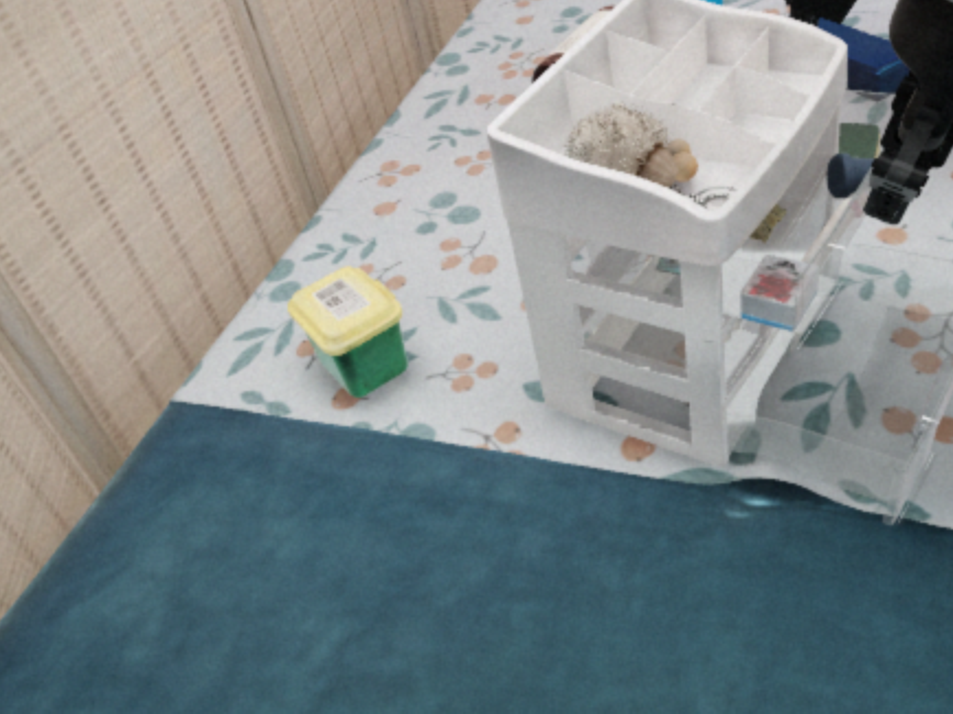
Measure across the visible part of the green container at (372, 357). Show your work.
Real size ≈ 6.8 cm
Edges: (325, 367), (405, 355)
Size in the image = √((405 - 325)² + (367 - 355)²) = 81 px
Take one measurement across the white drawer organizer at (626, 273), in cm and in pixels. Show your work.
Real size ≈ 30.8 cm
Edges: (658, 445), (803, 22)
Size in the image = √((803 - 658)² + (445 - 22)²) = 447 px
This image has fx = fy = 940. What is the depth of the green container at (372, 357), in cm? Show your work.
Distance from the camera = focal length × real size / size in the image = 940 × 6.8 / 81 = 78.9 cm
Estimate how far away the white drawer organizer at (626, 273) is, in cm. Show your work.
Distance from the camera = focal length × real size / size in the image = 940 × 30.8 / 447 = 64.8 cm
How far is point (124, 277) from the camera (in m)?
1.094
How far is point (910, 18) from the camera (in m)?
0.439
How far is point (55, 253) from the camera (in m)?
1.007
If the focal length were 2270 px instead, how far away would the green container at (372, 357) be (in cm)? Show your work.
Distance from the camera = focal length × real size / size in the image = 2270 × 6.8 / 81 = 190.6 cm
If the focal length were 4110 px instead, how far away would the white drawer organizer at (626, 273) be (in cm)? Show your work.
Distance from the camera = focal length × real size / size in the image = 4110 × 30.8 / 447 = 283.2 cm
